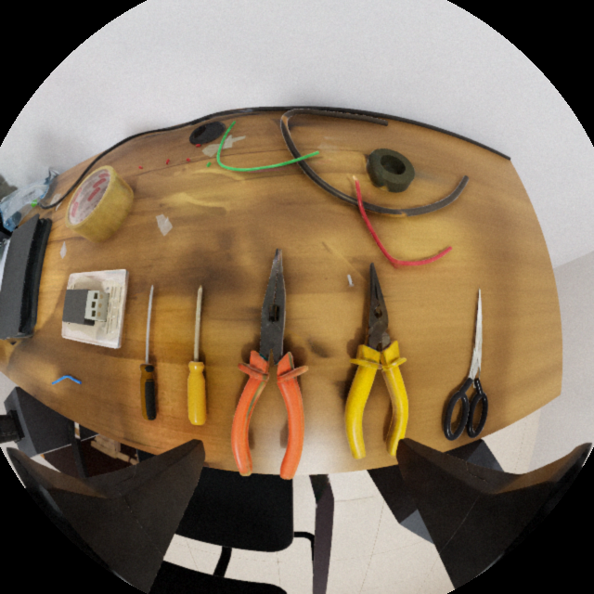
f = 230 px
aligned with the screwdriver seen at (194, 389) within 4 centimetres?
no

Determine the left-right offset of the scissors seen at (471, 379) from the fingertips.
right by 17.8 centimetres

What's the range from the camera to the scissors seen at (471, 379)?
17.8 centimetres

Give the along-axis distance from the fingertip plane to the yellow handled pliers seen at (355, 400).
8.4 centimetres

In the wrist camera image, what side-to-side and up-down translation aligns the tool tip with the orange handled long-nose pliers seen at (260, 375)?
left by 3.0 centimetres, then up by 0.9 centimetres

State the gripper-frame displacement from the fingertips to pixel (323, 184).
right by 2.6 centimetres, then up by 18.7 centimetres, then forward by 13.9 centimetres

What's the approach distance from the fingertips to pixel (386, 339)?
9.8 centimetres

